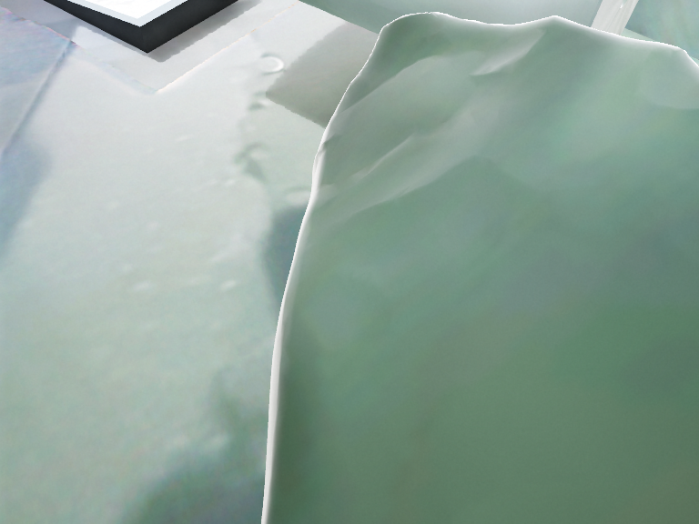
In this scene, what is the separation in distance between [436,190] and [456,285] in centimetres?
3.9

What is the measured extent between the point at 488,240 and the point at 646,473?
67mm

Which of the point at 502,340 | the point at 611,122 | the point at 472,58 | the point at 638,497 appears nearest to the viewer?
the point at 638,497

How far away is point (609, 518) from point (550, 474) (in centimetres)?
1.3

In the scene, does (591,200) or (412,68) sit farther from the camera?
(412,68)

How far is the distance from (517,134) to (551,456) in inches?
3.83

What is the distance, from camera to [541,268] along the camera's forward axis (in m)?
0.135

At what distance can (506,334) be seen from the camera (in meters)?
0.130

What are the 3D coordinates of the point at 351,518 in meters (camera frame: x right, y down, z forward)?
(0.001, 0.058, 0.118)

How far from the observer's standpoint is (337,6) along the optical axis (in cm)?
30.4

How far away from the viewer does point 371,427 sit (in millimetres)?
131

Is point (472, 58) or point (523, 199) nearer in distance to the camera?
point (523, 199)

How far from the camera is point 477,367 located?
0.128m

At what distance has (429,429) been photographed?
123 mm

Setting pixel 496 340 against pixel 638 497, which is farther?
pixel 496 340

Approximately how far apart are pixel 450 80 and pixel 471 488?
0.504 ft

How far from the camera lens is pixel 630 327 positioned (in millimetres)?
121

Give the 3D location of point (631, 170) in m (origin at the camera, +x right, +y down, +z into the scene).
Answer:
(0.075, -0.024, 0.138)

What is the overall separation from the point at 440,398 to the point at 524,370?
21 mm

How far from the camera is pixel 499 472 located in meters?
0.112

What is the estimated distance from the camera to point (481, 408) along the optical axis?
12.2 cm

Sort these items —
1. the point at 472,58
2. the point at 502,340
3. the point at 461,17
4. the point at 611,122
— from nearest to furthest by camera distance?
the point at 502,340, the point at 611,122, the point at 472,58, the point at 461,17

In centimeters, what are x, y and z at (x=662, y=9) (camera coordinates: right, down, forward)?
(20.9, -16.9, 34.9)
